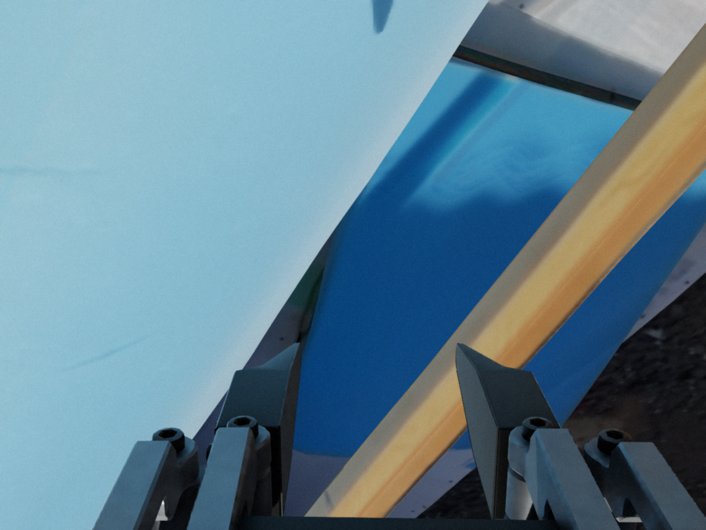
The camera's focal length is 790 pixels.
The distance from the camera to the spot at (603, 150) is 15.3 in.
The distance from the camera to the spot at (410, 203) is 31.8 in.
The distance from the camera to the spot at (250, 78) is 8.3 in.
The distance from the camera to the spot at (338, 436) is 39.7 in.
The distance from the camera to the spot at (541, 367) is 39.6 in.
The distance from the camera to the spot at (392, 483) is 18.7 in.
